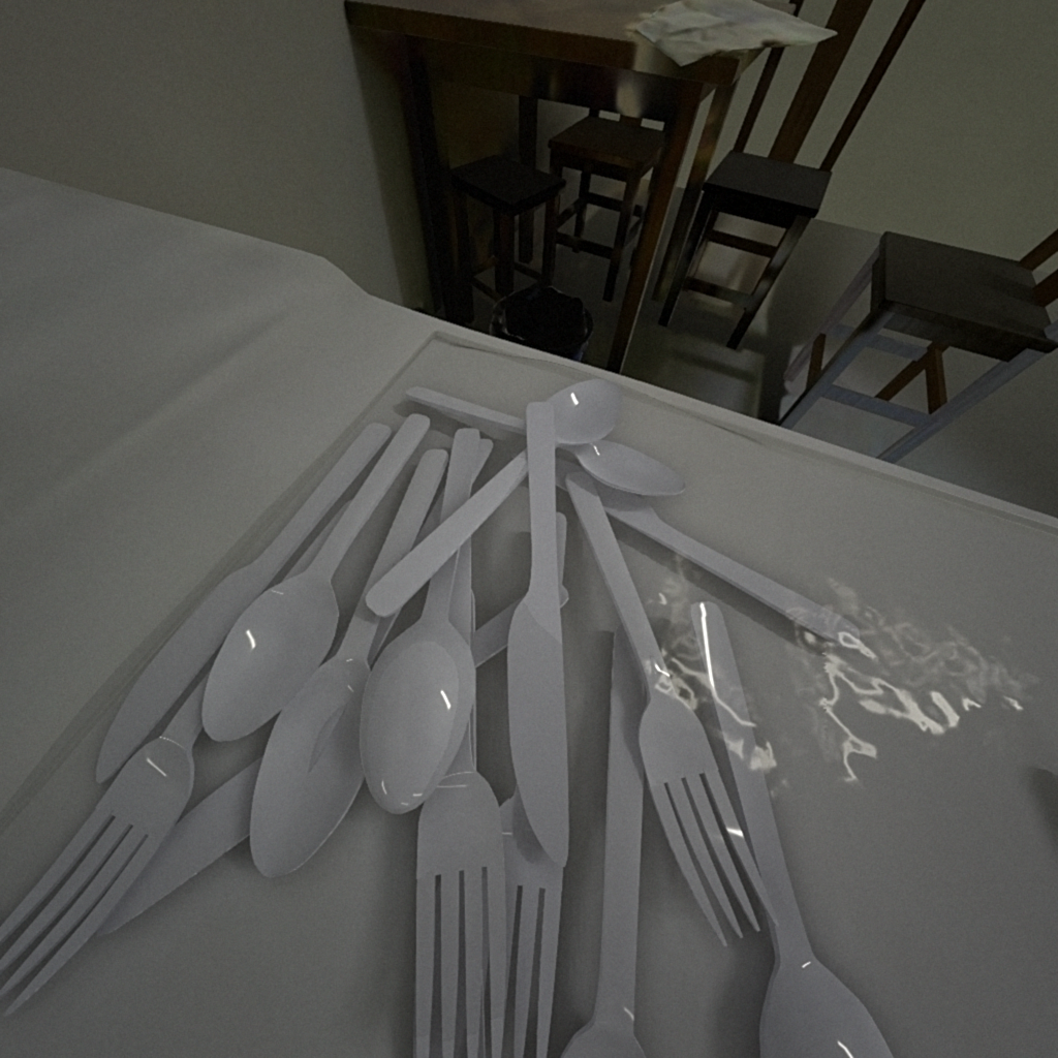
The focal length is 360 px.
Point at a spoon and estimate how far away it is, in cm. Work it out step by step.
Location: (400, 737)
Endpoints: (370, 714), (450, 734)
Size in the image = sqrt((450 - 370)^2 + (734 - 714)^2) = 82 px
True size: about 2.4 cm
Depth = focal length * true size / size in the image = 360 * 2.4 / 82 = 10.5 cm
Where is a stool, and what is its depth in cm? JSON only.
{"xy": [517, 185], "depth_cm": 103.7}
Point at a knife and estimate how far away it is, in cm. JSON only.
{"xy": [541, 595], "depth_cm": 12.6}
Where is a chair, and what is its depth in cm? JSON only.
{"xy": [751, 196], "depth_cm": 107.0}
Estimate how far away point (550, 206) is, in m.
1.118
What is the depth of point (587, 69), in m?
0.755
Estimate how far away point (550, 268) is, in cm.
126.2
